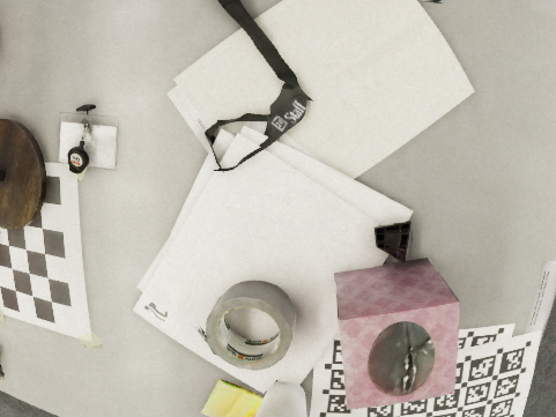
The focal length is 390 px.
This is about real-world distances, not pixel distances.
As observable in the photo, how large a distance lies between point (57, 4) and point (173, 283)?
421mm

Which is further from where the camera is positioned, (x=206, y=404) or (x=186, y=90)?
(x=206, y=404)

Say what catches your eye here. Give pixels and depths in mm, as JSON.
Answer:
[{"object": "paper sheets", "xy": [331, 25], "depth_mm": 402}, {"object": "checkerboard paper", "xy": [57, 300], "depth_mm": 532}, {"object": "white paper cup", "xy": [287, 401], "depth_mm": 457}, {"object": "yellow sticky notes", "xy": [235, 410], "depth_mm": 531}, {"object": "black lanyard", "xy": [281, 118], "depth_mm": 426}, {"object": "pink tissue box", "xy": [413, 334], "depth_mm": 334}]

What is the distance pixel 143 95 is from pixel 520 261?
0.521m

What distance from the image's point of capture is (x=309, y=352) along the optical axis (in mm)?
492

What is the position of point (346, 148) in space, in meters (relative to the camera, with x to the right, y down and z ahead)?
(0.077, -0.067, 0.433)

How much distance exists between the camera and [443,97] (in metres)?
0.405

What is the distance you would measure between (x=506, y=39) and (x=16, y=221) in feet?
2.321

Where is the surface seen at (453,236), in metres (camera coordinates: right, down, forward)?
(0.212, 0.036, 0.441)

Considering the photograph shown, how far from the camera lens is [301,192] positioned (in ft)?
1.450

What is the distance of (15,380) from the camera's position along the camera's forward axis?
601mm

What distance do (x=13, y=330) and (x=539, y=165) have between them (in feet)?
2.794

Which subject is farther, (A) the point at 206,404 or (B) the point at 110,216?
(A) the point at 206,404

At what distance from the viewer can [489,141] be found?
0.411 meters

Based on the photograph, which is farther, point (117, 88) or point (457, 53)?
point (117, 88)

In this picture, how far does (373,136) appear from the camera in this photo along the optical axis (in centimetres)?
42.6

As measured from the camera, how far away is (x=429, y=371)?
1.125ft

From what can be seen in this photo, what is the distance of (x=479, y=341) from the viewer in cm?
46.6
